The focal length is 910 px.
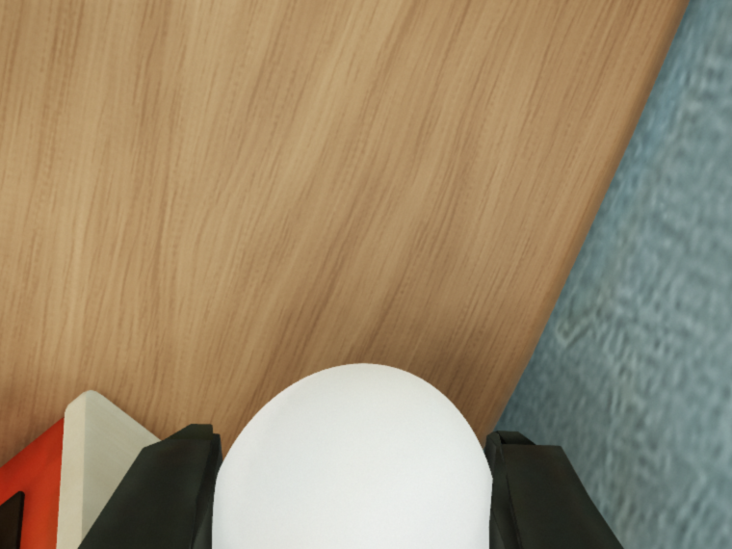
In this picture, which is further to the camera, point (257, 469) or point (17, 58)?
point (17, 58)

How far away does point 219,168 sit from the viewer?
0.230m

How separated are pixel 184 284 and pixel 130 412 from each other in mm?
43

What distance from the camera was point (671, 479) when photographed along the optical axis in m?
0.230

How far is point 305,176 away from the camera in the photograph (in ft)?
0.779

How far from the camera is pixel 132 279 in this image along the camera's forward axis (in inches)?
9.39

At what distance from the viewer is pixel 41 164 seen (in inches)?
8.62

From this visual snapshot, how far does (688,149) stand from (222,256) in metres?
0.129

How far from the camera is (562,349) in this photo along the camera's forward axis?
0.933 ft

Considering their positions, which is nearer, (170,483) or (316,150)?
(170,483)

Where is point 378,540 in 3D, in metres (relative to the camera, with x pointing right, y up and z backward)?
(0.002, -0.034, -0.115)

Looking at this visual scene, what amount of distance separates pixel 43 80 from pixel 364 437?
5.32 inches

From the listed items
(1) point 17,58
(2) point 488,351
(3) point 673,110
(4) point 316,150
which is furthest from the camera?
(2) point 488,351

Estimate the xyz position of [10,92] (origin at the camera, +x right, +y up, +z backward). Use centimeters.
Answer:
(-8.2, 4.2, -21.0)

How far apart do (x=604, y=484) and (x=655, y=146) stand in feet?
0.316

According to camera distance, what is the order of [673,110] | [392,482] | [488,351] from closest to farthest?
[392,482], [673,110], [488,351]

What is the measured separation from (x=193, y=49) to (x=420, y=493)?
136 millimetres

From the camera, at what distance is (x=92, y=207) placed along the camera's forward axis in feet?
0.745

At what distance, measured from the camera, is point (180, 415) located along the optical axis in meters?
0.262

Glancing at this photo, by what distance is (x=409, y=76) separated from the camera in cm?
23.2

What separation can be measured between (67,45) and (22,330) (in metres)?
0.076

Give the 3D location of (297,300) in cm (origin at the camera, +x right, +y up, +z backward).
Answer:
(-1.9, -0.7, -25.4)
